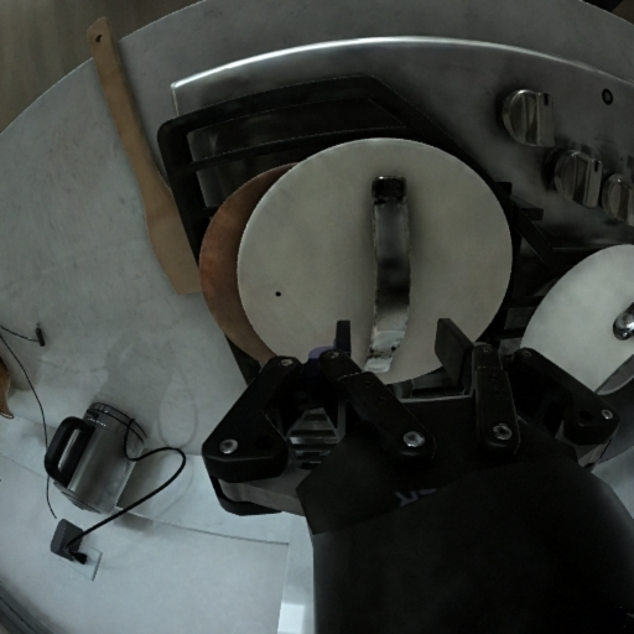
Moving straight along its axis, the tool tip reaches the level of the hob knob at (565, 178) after 2.0in.
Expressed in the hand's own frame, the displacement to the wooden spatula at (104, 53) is 9.0in left, 8.7in up and 2.5in forward.
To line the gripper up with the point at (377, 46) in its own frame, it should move 0.1in left and 7.4in up.
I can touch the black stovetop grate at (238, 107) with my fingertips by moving 3.7in left, 5.2in up and 1.5in forward.
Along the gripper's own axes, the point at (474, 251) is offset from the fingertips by 2.5in right, 1.6in up and 1.7in forward.
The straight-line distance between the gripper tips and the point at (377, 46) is 7.8in.
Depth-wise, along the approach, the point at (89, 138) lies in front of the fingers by 3.5in.
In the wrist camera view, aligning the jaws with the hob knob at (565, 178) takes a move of 5.7in right and 4.2in up.
